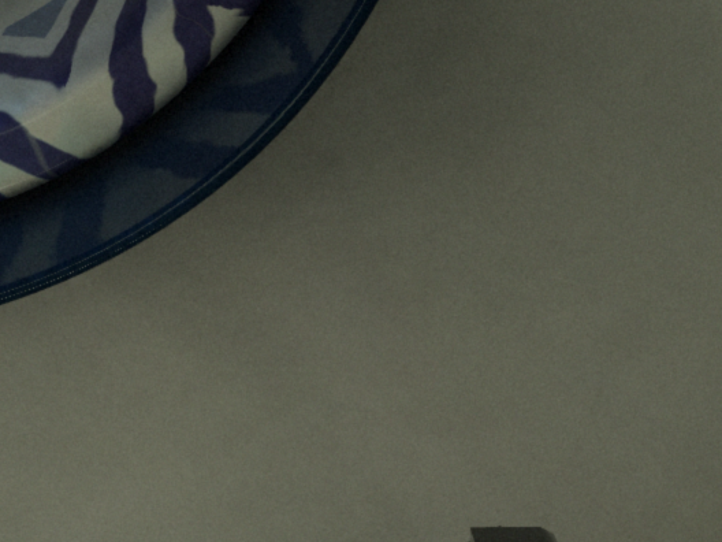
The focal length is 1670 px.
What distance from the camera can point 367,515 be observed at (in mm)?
291

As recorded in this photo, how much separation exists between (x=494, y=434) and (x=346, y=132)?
2.28 inches

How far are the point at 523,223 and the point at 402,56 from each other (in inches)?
1.37

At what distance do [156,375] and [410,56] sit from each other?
0.229 ft

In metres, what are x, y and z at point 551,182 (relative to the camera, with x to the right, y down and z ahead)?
(0.032, -0.015, 0.283)

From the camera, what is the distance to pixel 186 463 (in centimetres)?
28.9

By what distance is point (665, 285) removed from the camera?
28.6 cm

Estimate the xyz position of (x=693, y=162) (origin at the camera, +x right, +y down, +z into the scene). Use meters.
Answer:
(0.056, -0.018, 0.282)

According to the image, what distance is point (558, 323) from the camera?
286 mm

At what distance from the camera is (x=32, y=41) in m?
0.242

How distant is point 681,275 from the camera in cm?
28.5

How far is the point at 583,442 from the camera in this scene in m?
0.289

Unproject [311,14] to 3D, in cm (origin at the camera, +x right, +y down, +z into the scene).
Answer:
(-0.7, -3.4, 22.1)

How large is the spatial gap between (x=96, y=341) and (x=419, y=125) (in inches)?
2.62

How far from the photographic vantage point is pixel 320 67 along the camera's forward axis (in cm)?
21.2

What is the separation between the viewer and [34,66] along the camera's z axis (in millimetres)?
234
